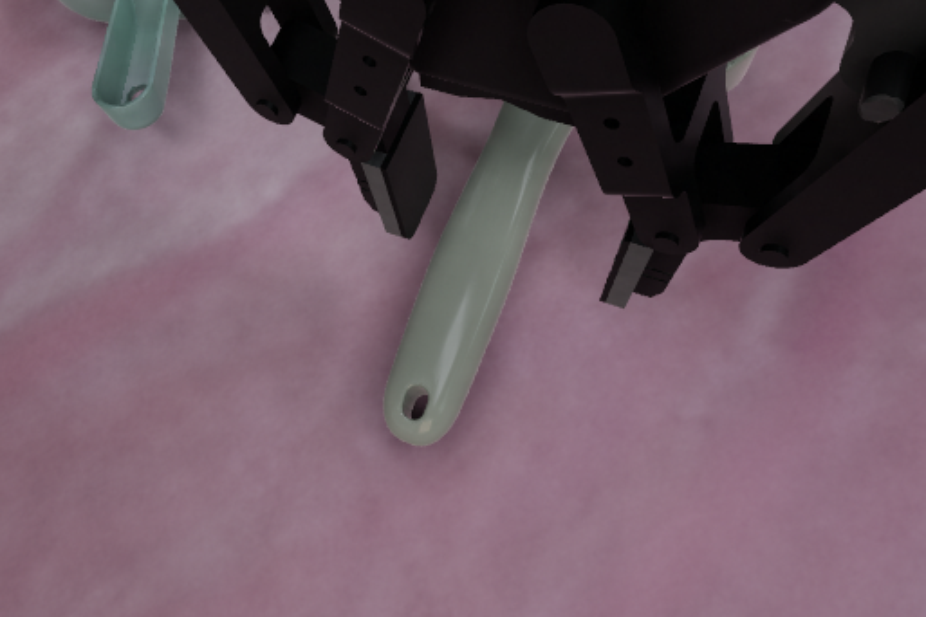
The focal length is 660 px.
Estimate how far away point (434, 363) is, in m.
0.203
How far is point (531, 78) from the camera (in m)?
0.107
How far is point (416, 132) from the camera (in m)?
0.163
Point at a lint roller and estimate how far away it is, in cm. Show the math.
Location: (448, 372)
Endpoints: (429, 261), (508, 291)
Size in pixels = √((508 − 429)² + (291 − 261)²) = 85 px
Actual size ≈ 2.6 cm
Distance = focal length × actual size ÷ size in pixels = 660 × 2.6 ÷ 85 = 20.2 cm
